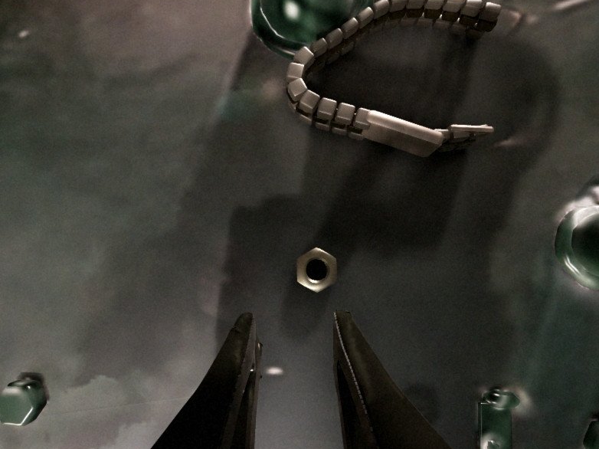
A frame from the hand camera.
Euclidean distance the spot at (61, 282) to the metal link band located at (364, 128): 5.4 inches
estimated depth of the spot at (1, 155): 5.3 inches
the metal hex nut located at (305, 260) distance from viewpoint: 4.8 inches
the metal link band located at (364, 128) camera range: 4.9 inches
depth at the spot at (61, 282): 5.0 inches
